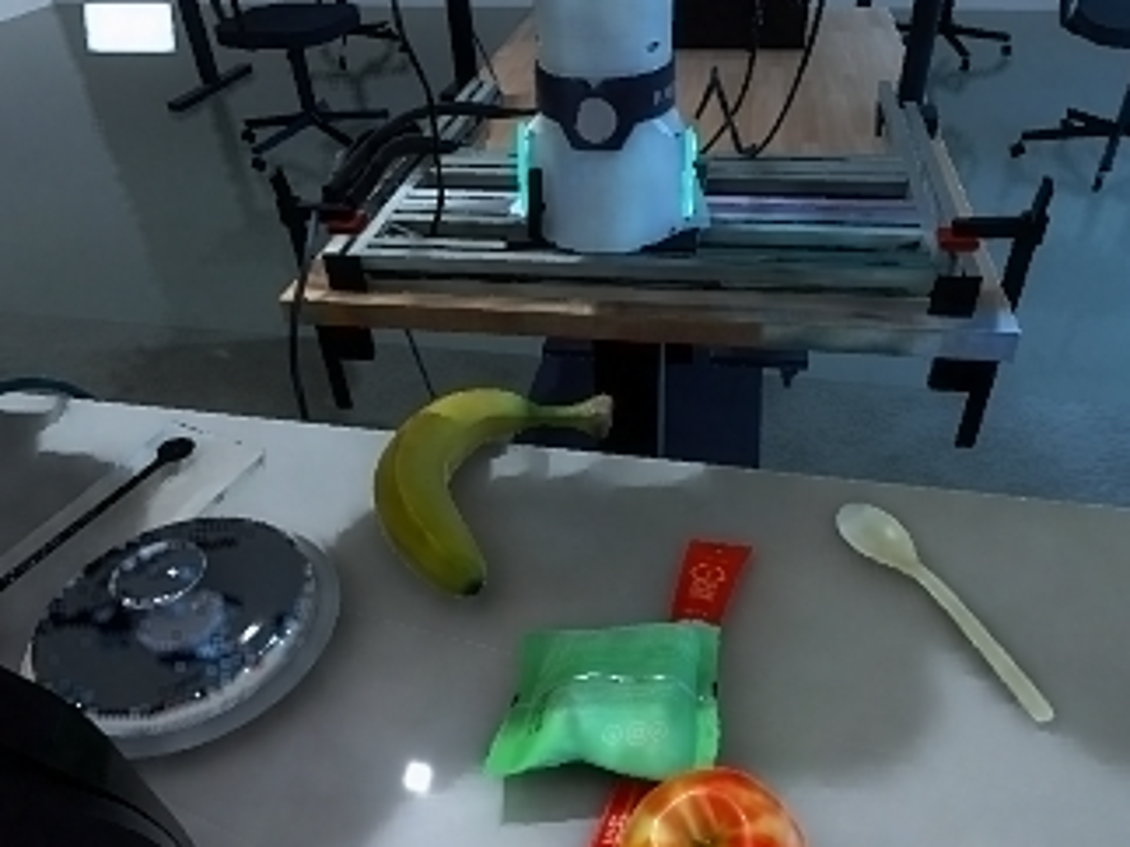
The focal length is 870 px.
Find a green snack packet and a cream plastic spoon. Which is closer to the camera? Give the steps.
Green snack packet: pixel (666, 719), depth ≈ 36.3 cm
Cream plastic spoon: pixel (883, 533), depth ≈ 48.5 cm
Compare the depths: 36.3 < 48.5
Closer: green snack packet
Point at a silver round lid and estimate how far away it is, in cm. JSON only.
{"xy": [225, 582], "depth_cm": 43.1}
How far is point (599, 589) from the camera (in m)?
0.47
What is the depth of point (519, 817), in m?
0.37
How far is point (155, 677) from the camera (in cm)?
39.0
